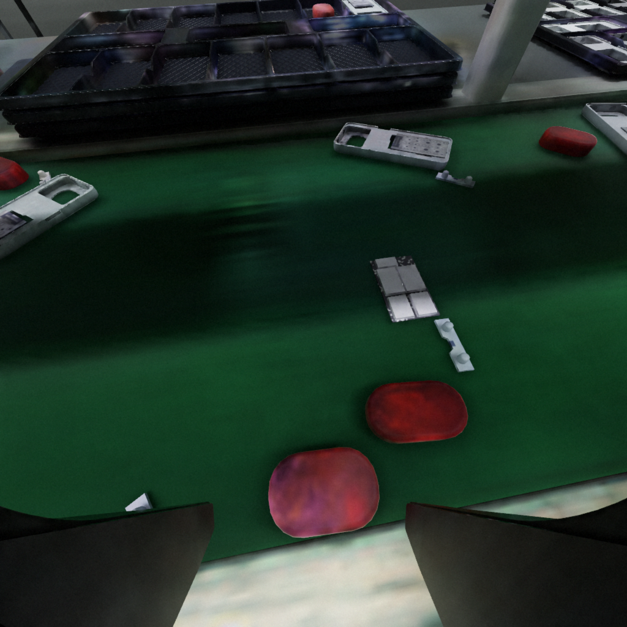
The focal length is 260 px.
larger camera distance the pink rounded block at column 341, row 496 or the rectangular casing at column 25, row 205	the rectangular casing
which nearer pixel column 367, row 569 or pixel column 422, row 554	pixel column 422, row 554
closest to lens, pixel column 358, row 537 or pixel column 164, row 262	pixel column 358, row 537
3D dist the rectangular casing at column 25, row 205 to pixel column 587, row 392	515 mm
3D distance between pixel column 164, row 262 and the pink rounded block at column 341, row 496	230 mm
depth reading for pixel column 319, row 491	132 mm
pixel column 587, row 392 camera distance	167 mm
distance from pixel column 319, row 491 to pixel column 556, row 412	156 mm
